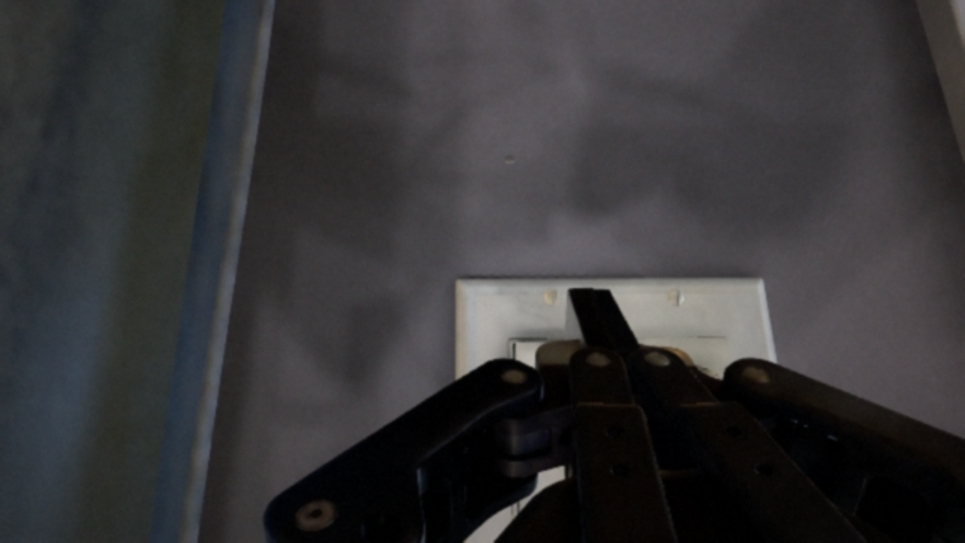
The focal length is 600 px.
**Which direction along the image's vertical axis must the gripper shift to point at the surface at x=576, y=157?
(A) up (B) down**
A

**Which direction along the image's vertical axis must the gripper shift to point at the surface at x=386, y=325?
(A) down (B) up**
A

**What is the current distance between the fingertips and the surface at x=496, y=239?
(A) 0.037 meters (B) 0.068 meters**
B

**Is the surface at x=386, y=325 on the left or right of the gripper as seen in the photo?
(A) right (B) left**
B

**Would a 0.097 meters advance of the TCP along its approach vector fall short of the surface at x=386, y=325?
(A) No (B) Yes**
A

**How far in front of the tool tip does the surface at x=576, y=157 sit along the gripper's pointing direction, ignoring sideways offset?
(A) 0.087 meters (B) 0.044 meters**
A

